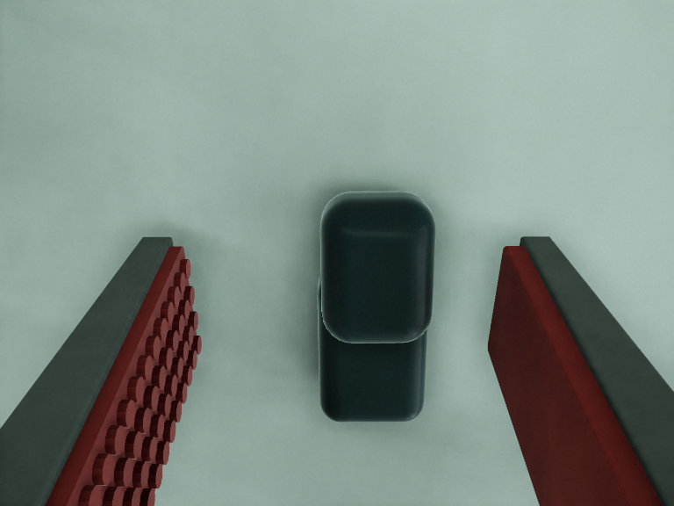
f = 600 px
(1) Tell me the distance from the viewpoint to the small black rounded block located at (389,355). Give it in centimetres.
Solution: 11 centimeters
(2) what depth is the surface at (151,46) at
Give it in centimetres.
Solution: 10 centimeters
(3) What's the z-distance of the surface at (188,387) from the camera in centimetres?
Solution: 12 centimeters
